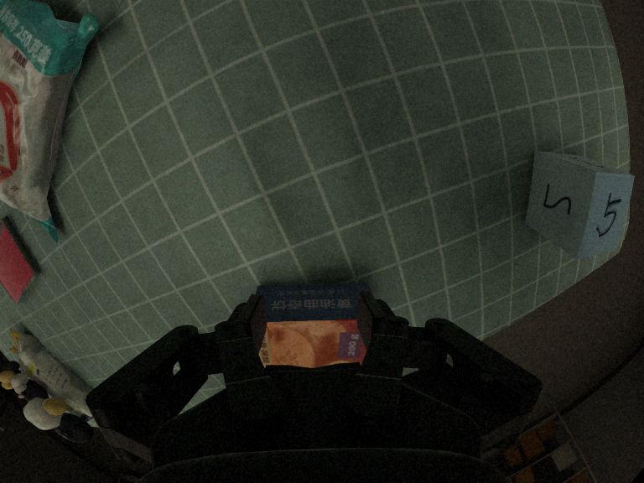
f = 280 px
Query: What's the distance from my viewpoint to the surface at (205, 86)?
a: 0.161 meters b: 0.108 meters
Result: a: 0.161 meters
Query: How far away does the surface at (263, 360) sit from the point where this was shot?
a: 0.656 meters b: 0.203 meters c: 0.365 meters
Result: b: 0.203 meters
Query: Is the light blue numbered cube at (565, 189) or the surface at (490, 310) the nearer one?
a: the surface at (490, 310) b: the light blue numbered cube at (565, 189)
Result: b: the light blue numbered cube at (565, 189)
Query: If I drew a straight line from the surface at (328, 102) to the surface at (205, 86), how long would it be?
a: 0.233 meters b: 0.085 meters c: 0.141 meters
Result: b: 0.085 meters
